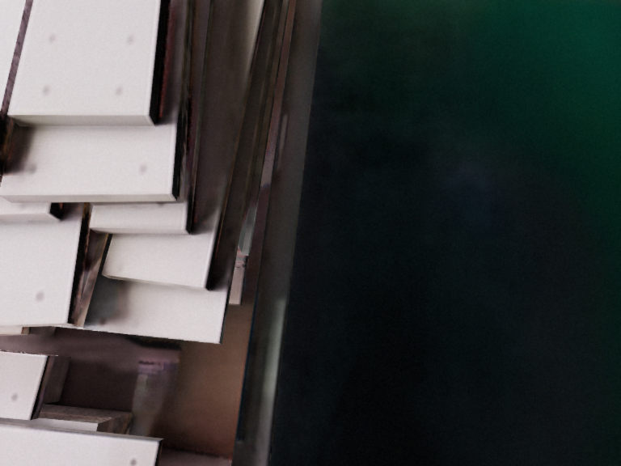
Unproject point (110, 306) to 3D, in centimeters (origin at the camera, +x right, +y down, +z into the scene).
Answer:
(-19.5, 7.1, 40.1)

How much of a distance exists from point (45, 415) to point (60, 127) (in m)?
0.386

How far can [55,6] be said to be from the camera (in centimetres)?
40.0

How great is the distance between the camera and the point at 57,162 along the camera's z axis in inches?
14.48

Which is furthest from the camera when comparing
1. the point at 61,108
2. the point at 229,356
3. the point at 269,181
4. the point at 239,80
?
the point at 269,181

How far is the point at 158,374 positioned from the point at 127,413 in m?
0.067

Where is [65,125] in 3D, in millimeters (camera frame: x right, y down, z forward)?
(-225, -99, 378)

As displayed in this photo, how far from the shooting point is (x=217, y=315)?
15.88 inches

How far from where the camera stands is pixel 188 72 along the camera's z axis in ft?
1.454

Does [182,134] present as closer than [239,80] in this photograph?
Yes

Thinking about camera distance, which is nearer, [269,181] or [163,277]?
[163,277]

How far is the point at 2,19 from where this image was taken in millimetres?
392

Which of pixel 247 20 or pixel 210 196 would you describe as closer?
pixel 210 196

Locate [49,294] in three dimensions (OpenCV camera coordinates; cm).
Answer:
(-23.3, 5.5, 36.6)

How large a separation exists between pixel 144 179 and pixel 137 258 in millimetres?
82

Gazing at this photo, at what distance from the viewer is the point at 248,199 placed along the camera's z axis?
0.559 m

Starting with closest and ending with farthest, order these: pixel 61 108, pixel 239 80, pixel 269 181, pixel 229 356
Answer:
pixel 61 108 → pixel 239 80 → pixel 229 356 → pixel 269 181

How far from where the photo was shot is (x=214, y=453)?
0.621 metres

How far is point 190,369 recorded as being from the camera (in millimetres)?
657

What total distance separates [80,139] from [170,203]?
96mm

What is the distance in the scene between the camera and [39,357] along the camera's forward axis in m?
0.516

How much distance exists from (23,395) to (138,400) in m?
0.171

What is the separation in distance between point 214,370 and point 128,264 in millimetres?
324
